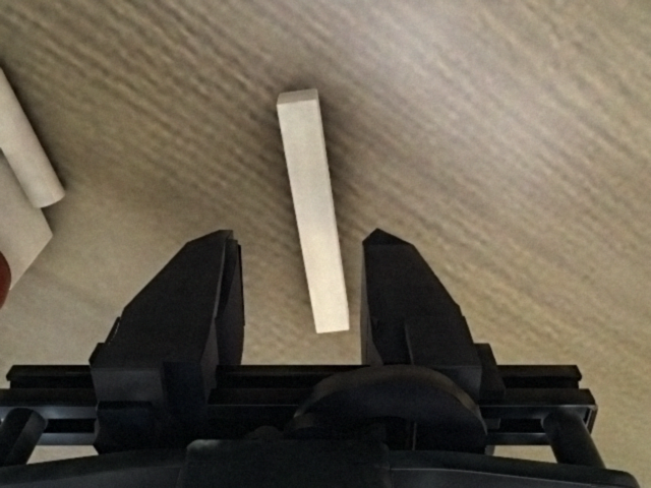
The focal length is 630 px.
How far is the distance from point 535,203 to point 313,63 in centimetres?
7.2

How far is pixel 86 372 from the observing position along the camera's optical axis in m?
0.109

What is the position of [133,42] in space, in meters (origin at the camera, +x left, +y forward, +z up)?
(0.047, 0.154, 0.049)

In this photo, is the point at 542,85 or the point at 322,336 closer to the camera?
the point at 542,85

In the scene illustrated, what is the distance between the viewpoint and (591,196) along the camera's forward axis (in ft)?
0.572

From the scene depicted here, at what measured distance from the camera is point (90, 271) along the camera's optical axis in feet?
0.611

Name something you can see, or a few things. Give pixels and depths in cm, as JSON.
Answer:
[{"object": "small wooden rod", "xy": [18, 153], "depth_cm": 15.9}]

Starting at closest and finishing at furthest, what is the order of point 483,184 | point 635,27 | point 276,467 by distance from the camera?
1. point 276,467
2. point 635,27
3. point 483,184

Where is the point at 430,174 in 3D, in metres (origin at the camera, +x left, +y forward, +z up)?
(-0.029, 0.171, 0.019)

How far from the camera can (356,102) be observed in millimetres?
161

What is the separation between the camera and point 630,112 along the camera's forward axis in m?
0.162

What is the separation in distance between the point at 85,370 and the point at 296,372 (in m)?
0.037

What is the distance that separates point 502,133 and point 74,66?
4.34 inches

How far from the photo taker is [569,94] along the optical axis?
160mm

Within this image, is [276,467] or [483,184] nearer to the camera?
[276,467]

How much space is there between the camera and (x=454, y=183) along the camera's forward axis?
0.172 metres

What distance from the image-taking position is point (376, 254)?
13.1cm

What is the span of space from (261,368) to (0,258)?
0.251 ft
